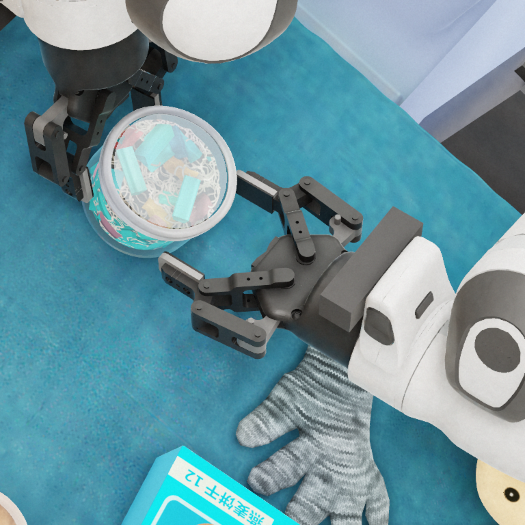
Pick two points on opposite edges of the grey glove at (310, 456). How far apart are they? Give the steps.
Actual size ~ 12.1 cm
Edge pixels: (297, 365), (320, 522)
Size in the image = sqrt((320 - 297)**2 + (522 - 365)**2) = 159 px
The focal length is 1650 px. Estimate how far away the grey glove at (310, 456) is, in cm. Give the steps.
Depth = focal length * actual size / size in the image = 1650 * 12.1 / 159 = 125.6 cm
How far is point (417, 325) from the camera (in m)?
1.124
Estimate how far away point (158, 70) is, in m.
1.224
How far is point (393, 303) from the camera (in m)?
1.093
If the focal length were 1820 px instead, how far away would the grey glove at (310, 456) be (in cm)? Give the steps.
Depth = focal length * actual size / size in the image = 1820 * 12.1 / 159 = 138.5 cm
